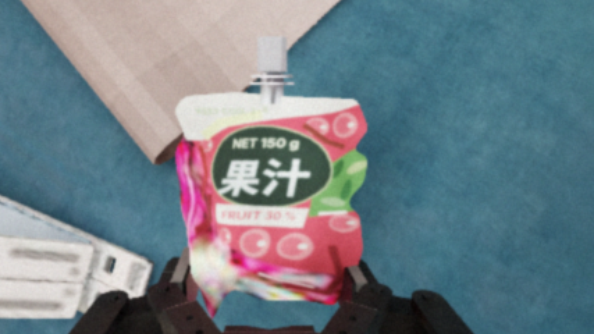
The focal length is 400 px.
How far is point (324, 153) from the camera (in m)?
0.179
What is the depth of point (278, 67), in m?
0.171
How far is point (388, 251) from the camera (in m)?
0.267
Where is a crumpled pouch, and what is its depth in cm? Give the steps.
Location: (259, 203)
Edge pixels: (259, 37), (289, 300)
Size in pixels = √((289 − 259)² + (300 − 37)²) = 265 px
Physical size ≈ 11.6 cm
Depth = focal length × physical size ÷ size in pixels = 400 × 11.6 ÷ 265 = 17.5 cm
